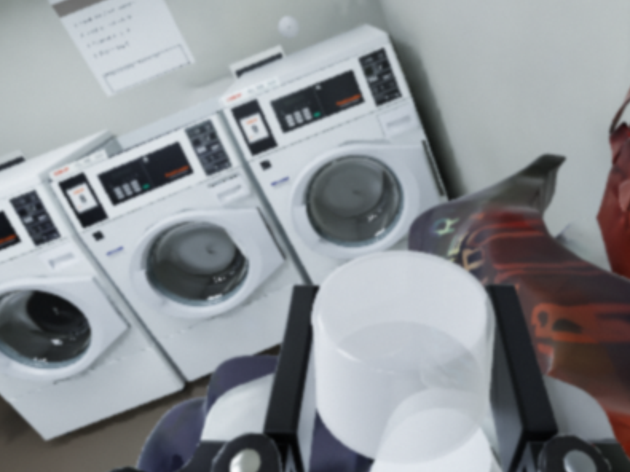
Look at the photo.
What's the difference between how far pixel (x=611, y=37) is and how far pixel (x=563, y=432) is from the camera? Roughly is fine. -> 41 centimeters
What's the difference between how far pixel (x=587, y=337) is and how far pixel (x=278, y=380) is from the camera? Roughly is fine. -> 12 centimeters
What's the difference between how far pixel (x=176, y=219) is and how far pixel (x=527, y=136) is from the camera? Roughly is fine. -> 93 centimeters
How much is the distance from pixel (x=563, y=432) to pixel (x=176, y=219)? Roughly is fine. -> 186 centimeters
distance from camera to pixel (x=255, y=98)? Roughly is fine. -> 172 centimeters
